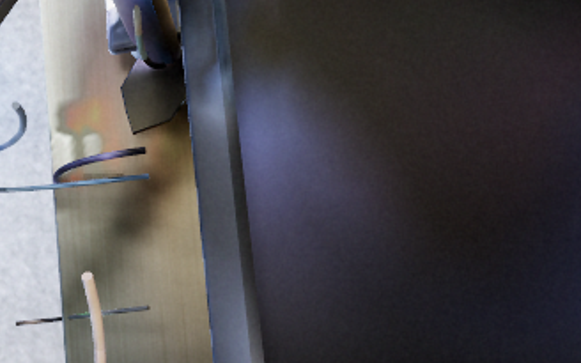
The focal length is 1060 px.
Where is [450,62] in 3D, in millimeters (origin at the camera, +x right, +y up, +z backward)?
(77, 57, -509)

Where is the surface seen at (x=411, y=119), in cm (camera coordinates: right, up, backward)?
(5.8, 3.0, -50.5)

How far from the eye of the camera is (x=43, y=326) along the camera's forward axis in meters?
1.448

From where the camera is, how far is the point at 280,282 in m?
0.493

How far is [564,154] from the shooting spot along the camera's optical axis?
0.504m

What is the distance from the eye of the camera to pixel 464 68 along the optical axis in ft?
1.668

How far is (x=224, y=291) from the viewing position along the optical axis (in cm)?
48.2

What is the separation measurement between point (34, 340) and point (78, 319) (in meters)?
0.771

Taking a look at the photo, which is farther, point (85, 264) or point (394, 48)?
point (85, 264)

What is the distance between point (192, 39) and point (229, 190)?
0.243ft

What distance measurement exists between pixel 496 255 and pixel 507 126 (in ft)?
0.202

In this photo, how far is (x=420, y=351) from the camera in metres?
0.491

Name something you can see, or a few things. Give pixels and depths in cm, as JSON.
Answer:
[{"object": "blue-grey cord", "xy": [18, 135], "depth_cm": 48.3}]

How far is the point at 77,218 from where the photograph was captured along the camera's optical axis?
72.2cm

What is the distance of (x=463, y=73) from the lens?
1.667 ft

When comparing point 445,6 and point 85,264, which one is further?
point 85,264

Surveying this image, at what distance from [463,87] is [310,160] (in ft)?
0.266
